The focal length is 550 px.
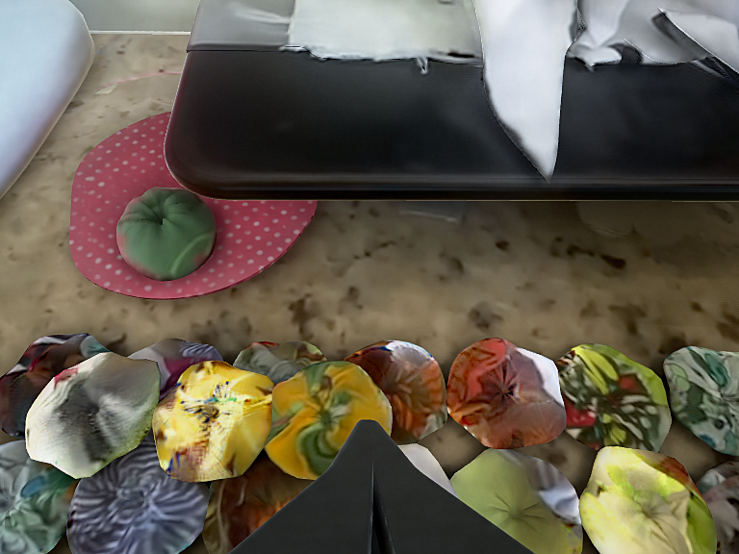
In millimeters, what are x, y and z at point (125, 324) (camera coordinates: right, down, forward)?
(-85, 17, 188)

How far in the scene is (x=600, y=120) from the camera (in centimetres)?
15.7

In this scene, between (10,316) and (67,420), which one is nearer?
(67,420)

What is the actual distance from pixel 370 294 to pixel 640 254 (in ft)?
0.346

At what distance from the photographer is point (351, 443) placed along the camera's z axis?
10.5 centimetres

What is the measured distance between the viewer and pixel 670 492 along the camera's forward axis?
15.6 cm

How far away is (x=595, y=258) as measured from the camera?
211mm

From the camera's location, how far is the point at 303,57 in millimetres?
168

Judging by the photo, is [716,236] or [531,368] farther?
[716,236]

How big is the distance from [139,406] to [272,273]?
0.218 ft

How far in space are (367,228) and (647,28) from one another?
112mm

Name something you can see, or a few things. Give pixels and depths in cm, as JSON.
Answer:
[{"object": "green fabric yo-yo", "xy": [165, 242], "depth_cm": 19.0}]

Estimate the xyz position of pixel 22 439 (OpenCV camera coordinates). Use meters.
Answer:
(-0.103, 0.048, 0.159)

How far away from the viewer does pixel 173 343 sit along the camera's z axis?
7.02 inches

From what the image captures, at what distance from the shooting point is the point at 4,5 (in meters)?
0.241

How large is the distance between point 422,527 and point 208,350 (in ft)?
0.406

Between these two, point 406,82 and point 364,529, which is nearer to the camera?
point 364,529

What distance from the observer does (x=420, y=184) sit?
0.140 m
